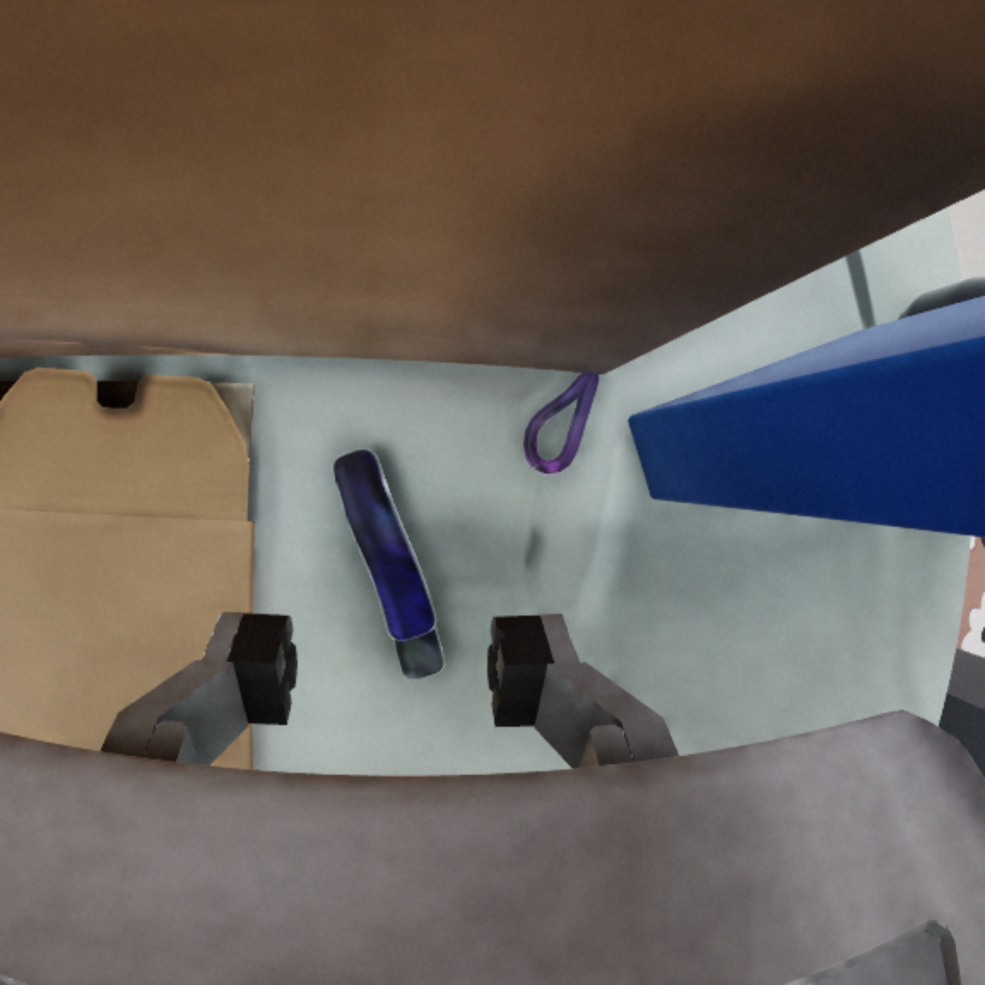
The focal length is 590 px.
Operator: how far from the small purple cutter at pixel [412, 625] are the gripper tips right now
Measure in centimeters.
Robot: 8.1
Operator: How far does the hand need to go straight ahead to be even with the spot at pixel [129, 248] (centimeters)?
Robot: 1.3
Operator: Say the depth of the spot at pixel [476, 471]. Measure in centimeters.
Robot: 21.6
Operator: How far must the end effector travel sideways and vertically to aim directly at the spot at pixel [129, 248] (centimeters)? Count right and up as positive.
Robot: (-5.1, +8.1)
Operator: left or right of the jaws: the spot at pixel [476, 471]
Robot: right
